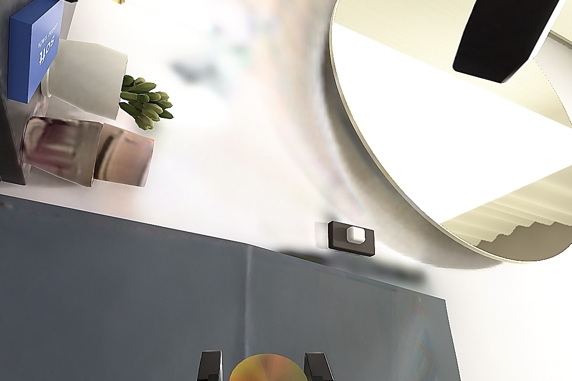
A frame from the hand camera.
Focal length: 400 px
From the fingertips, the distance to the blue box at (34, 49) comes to 27.3 cm.
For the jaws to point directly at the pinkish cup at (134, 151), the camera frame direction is up.
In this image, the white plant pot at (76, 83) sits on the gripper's left.
